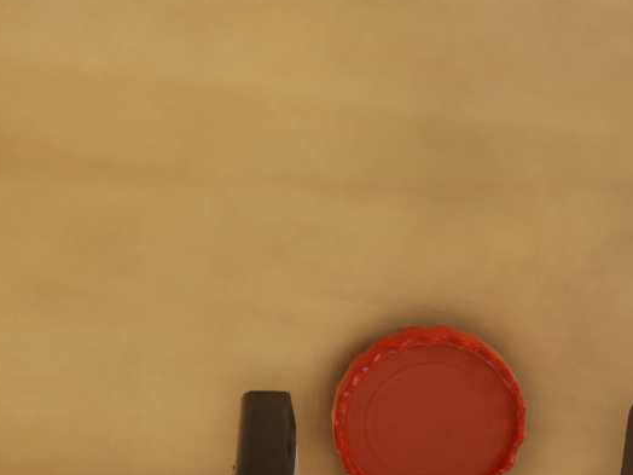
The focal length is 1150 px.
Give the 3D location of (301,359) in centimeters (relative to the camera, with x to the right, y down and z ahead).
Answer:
(-0.2, 2.0, 18.7)

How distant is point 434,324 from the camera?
18.7cm

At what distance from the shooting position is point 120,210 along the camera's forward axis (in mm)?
179

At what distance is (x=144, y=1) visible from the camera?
171mm

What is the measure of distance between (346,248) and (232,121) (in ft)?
0.09

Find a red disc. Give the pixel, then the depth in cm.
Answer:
(441, 446), 18.8 cm

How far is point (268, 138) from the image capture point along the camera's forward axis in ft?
0.58

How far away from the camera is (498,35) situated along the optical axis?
175 mm

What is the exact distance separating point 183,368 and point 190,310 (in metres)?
0.01

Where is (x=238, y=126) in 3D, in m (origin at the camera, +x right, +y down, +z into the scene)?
(-0.012, -0.017, 0.176)

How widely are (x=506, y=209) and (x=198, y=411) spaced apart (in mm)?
60

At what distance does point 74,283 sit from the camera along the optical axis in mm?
182

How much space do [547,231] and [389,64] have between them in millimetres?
37

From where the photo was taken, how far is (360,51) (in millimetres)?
174

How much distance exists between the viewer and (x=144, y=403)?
0.19m
